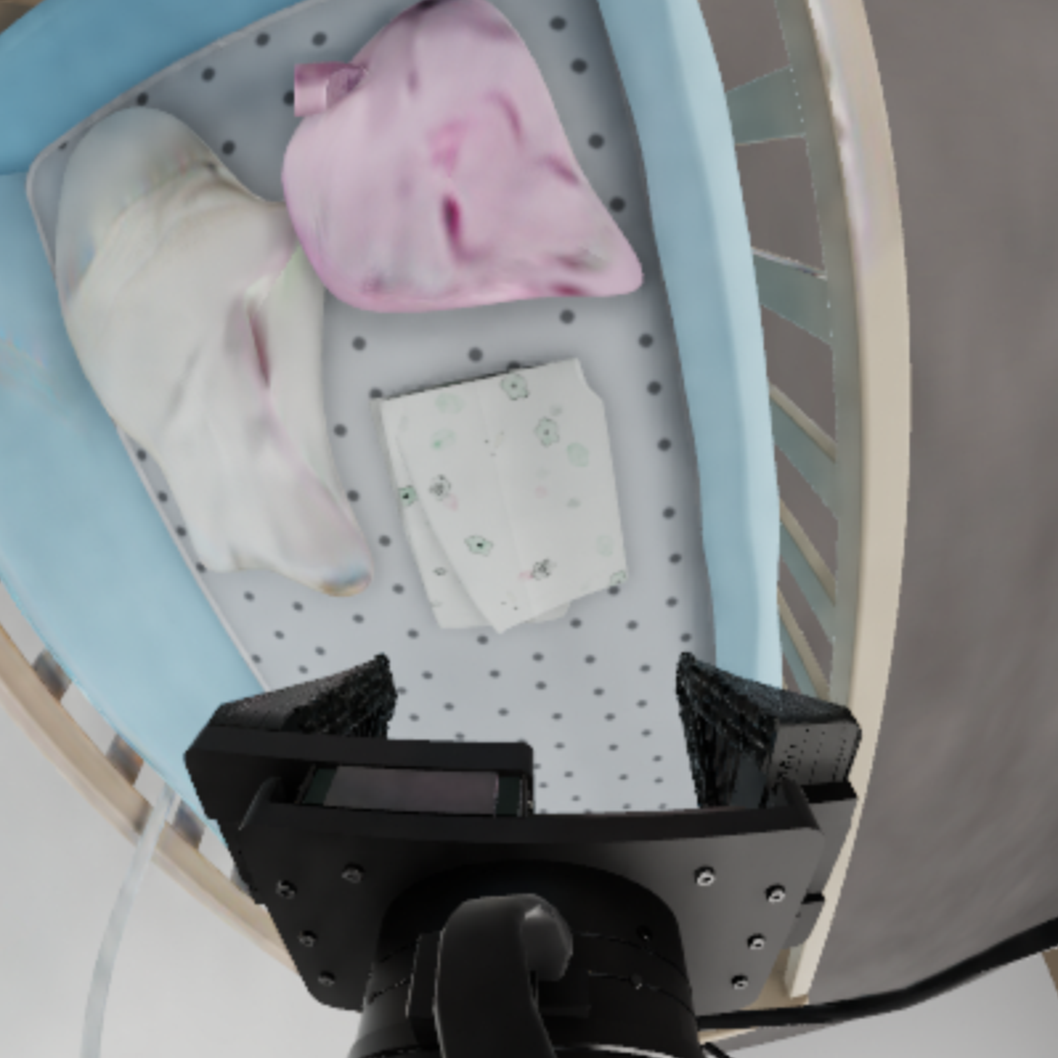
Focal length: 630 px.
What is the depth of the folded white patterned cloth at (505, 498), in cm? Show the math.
Actual size ≈ 14.7 cm
Edge pixels: (403, 524), (612, 472)
Apparent size = √((612 − 403)² + (524 − 472)²) = 215 px
Distance from the camera = focal length × actual size ÷ apparent size = 630 × 14.7 ÷ 215 = 43.1 cm
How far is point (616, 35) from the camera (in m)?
0.25
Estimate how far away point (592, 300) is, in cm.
35.8
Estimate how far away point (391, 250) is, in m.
0.29
